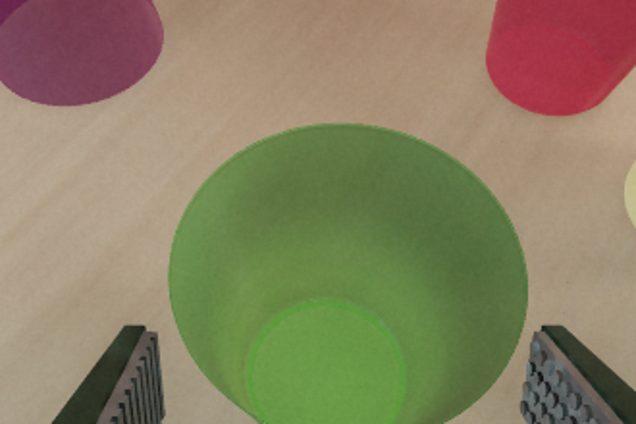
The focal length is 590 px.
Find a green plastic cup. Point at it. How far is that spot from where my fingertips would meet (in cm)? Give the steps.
Where the fingertips would meet: pixel (338, 347), depth ≈ 14.7 cm
Green plastic cup: pixel (394, 280), depth ≈ 18.9 cm
Ahead = object depth − fingertip depth = 18.9 − 14.7 = 4.2 cm
Right of the fingertips ≈ 2.1 cm
Down from the fingertips ≈ -1.7 cm
Straight-line distance = √(ahead² + right² + down²) = √(4.2² + 2.1² + (-1.7)²) = 5.0 cm
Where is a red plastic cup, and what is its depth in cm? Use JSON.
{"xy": [581, 20], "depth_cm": 20.2}
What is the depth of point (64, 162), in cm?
24.1
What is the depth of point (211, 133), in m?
0.248
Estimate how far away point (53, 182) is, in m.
0.237
